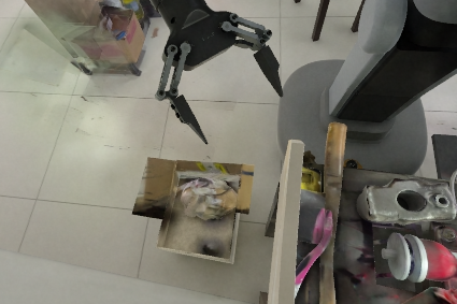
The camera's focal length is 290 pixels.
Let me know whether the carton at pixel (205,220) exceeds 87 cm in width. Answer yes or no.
no
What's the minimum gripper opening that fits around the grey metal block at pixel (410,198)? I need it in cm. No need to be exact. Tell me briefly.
I'd put it at 6 cm.
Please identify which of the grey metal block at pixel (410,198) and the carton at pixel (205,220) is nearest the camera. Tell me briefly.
Pretty sure it's the grey metal block.
